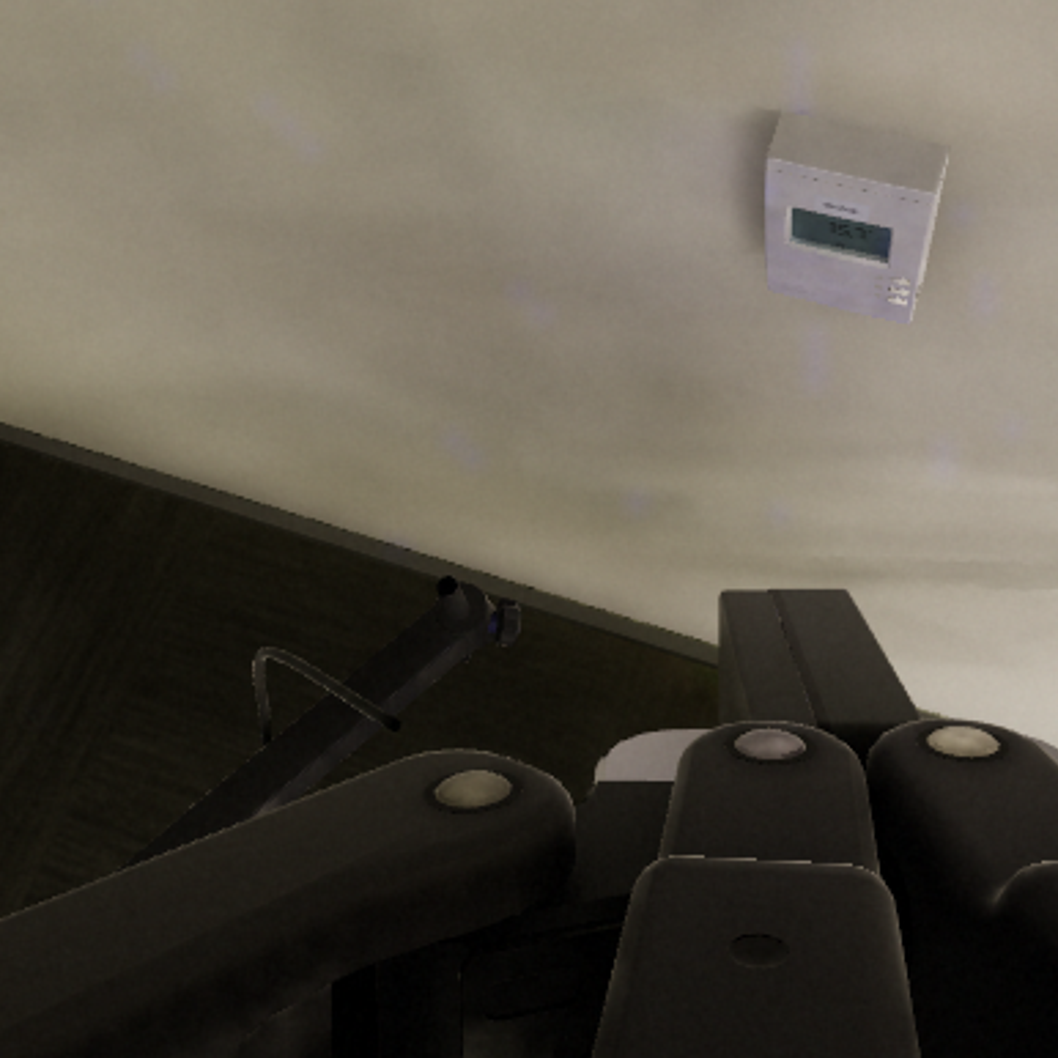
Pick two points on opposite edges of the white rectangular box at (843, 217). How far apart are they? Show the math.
Real span ≈ 7.5 cm
Edge pixels: (765, 201), (931, 235)
Span in pixels = √((931 − 765)² + (235 − 201)²) = 169 px
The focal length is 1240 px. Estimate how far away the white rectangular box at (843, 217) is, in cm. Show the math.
Distance from the camera = focal length × real span ÷ span in pixels = 1240 × 7.5 ÷ 169 = 55.0 cm
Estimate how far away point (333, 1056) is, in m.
0.074
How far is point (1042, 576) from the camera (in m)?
0.926
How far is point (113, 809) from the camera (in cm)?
155.5
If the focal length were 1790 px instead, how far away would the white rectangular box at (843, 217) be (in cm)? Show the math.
Distance from the camera = focal length × real span ÷ span in pixels = 1790 × 7.5 ÷ 169 = 79.4 cm
